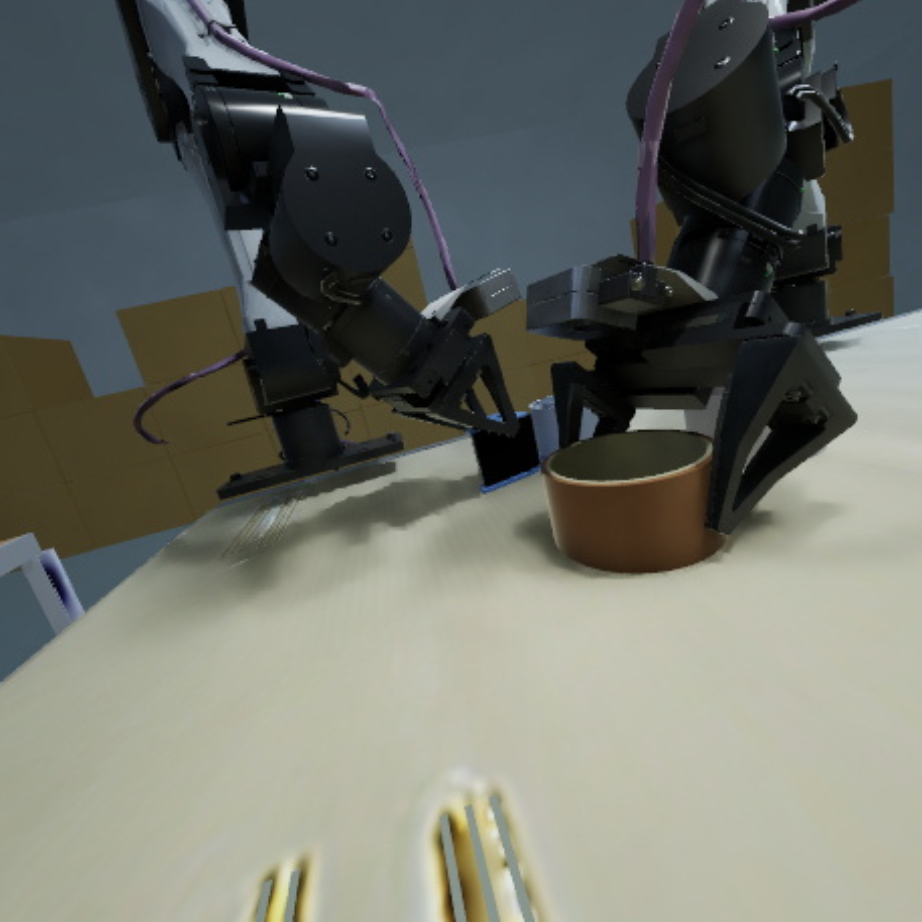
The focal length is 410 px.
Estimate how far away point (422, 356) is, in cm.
26.9
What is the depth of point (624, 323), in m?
0.191
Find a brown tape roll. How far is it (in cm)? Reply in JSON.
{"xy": [610, 501], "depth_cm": 17.9}
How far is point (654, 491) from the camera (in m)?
0.173
